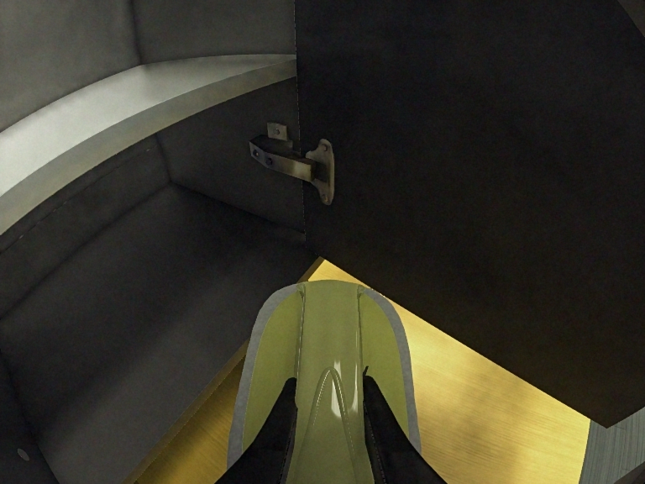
the point at x=317, y=386 range from camera - 8.0cm
camera range to the point at x=644, y=322 - 10.8cm
depth of the point at x=130, y=315 - 26.4cm
